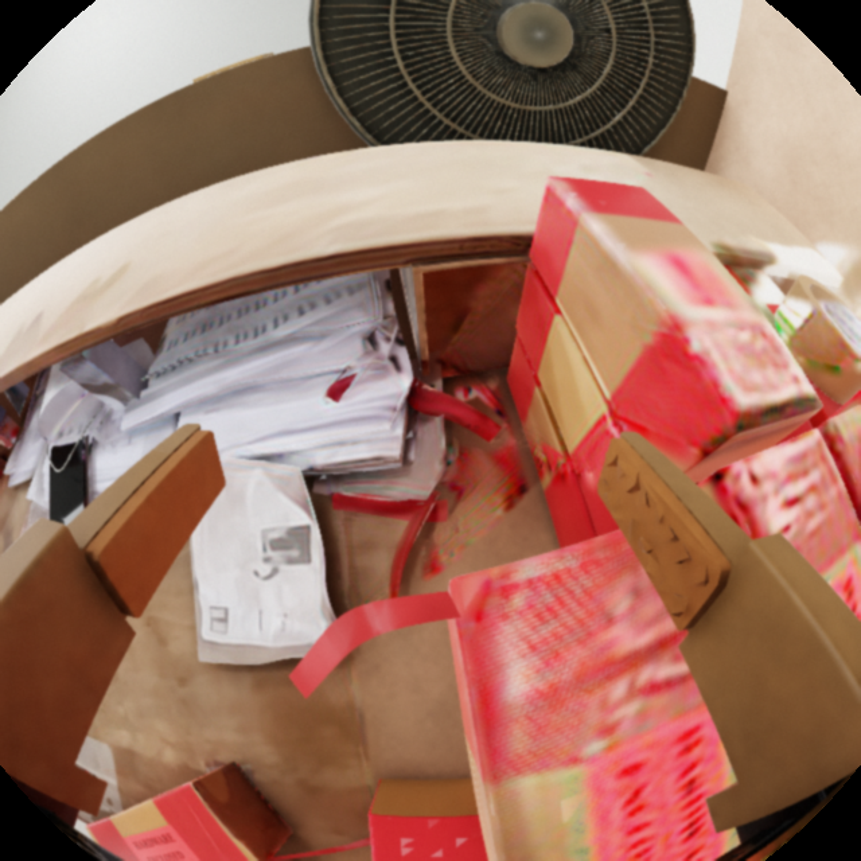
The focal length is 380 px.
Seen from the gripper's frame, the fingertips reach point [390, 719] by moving 2.4 cm left, 25.4 cm down and 4.8 cm forward.
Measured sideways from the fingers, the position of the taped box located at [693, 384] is 10.3 cm right.
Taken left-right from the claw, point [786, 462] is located 14.1 cm right.
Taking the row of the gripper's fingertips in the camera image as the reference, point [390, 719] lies below it.
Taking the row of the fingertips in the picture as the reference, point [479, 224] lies above it.
